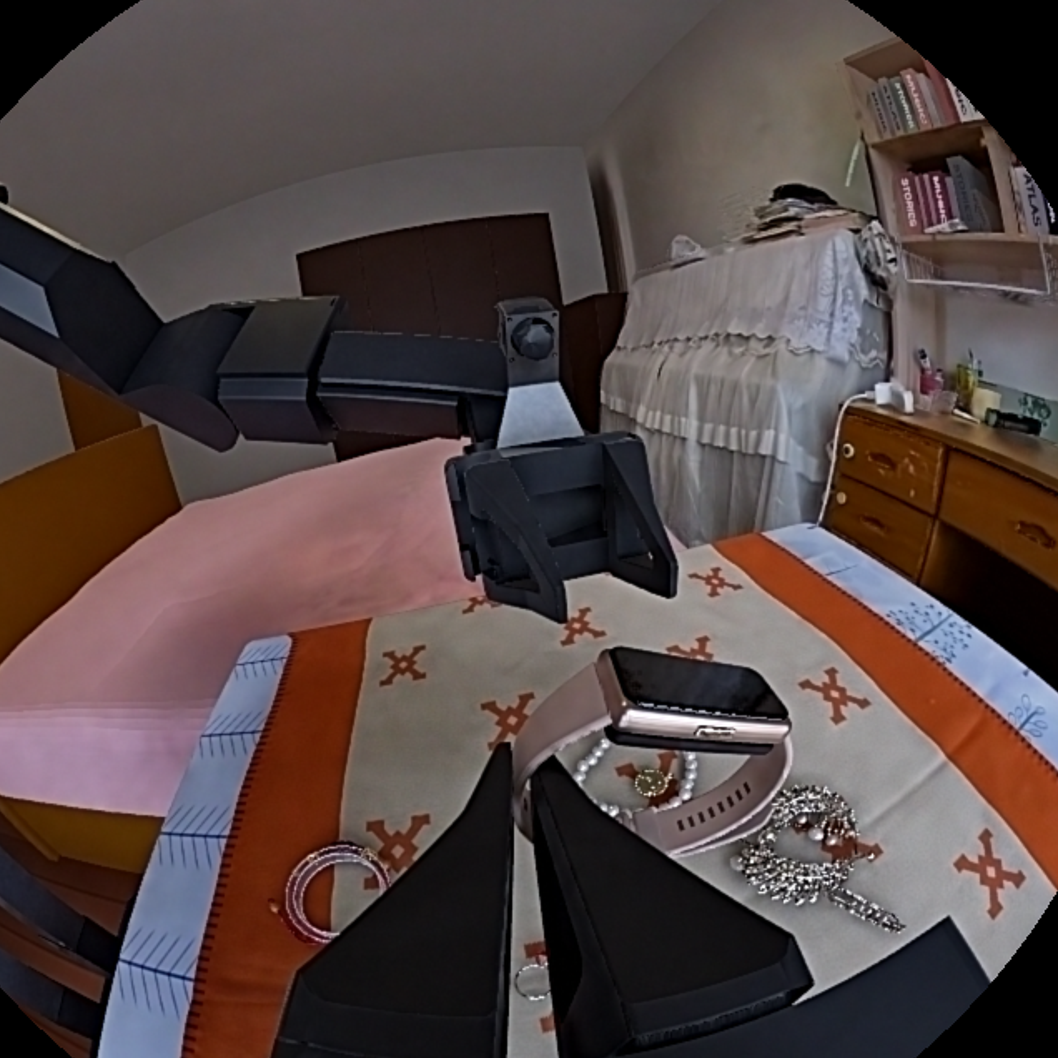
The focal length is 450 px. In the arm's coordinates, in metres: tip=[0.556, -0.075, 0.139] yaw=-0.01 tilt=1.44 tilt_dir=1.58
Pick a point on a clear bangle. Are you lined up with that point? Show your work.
Clear bangle: at (293, 907)
Spot straight below the gripper: (552, 930)
Gap right in the picture ≈ -0.133 m
Gap up in the picture ≈ 0.006 m
Picture right, in the arm's axes = (cos(yaw), sin(yaw)) = (cos(-0.01), sin(-0.01)) = (1.000, -0.010)
Picture up, in the arm's axes = (-sin(yaw), cos(yaw)) = (0.010, 1.000)
Move = gap right × picture right + gap up × picture up = -0.133 × (1.000, -0.010) + 0.006 × (0.010, 1.000) = (-0.133, 0.007) m
Target = tip + move = (0.556, -0.075) + (-0.133, 0.007) = (0.423, -0.068) m
Distance to move = √((-0.133)² + 0.007²) = 0.133 m
Lined up (within 0.02 m)? 0.133 ≥ 0.02, so no
